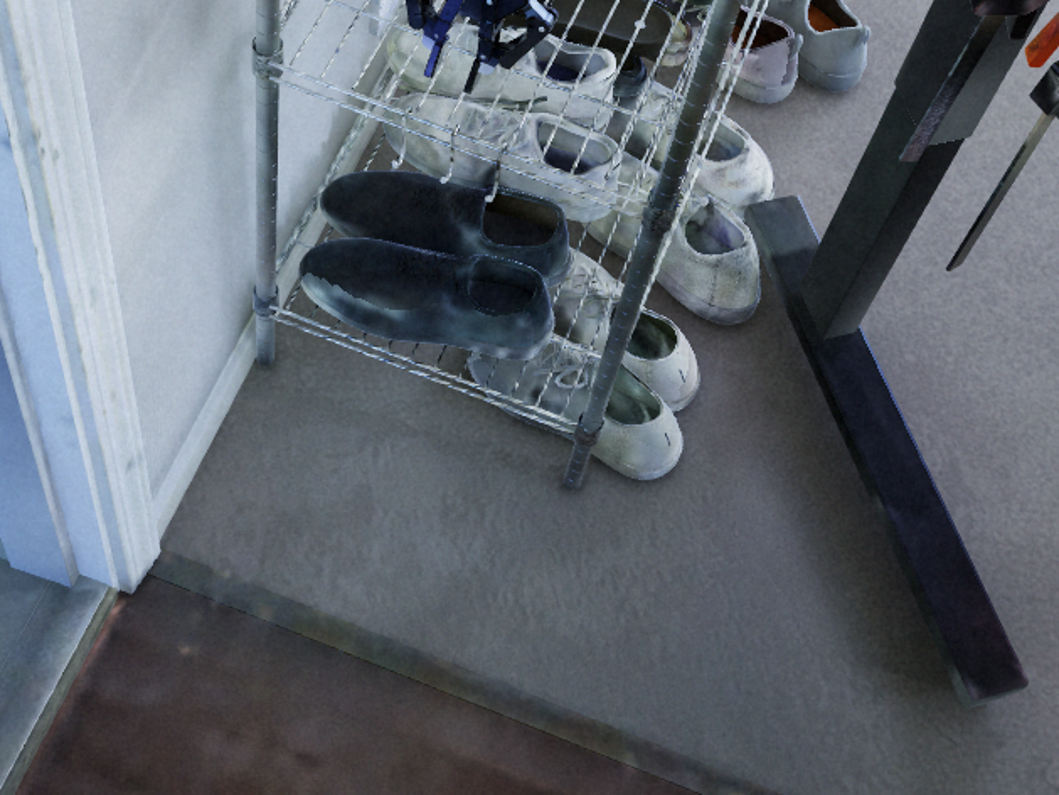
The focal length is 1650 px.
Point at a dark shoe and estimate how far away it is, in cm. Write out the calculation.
Location: (452, 295)
Edges: (298, 273), (553, 317)
Span in pixels = sqrt((553 - 298)**2 + (317 - 273)**2) = 259 px
Real span ~ 28.8 cm
Depth = focal length * real span / span in pixels = 1650 * 28.8 / 259 = 183.5 cm
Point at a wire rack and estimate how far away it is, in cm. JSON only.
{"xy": [707, 44], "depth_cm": 127.4}
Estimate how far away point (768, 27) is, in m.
2.30
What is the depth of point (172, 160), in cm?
144.3
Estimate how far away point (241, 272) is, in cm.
181.2
